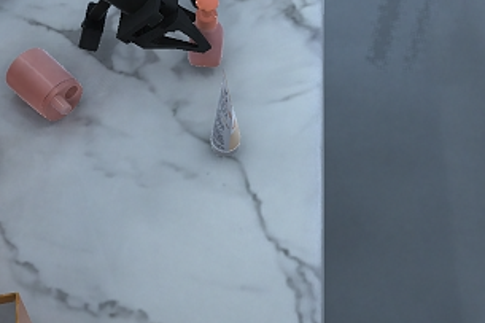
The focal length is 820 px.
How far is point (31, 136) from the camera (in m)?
0.909
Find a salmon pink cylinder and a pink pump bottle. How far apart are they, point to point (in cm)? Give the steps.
Salmon pink cylinder: at (65, 91), depth ≈ 89.9 cm
Pink pump bottle: at (202, 19), depth ≈ 92.5 cm
Difference in the image plane ≈ 16.7 cm
Depth difference = 92.5 − 89.9 = 2.6 cm
Total distance = √(difference in the image plane² + depth difference²) = √(16.7² + 2.6²) = 16.9 cm
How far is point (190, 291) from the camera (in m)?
0.817
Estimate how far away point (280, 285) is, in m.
0.831
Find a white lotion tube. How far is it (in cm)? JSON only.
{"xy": [229, 126], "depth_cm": 85.5}
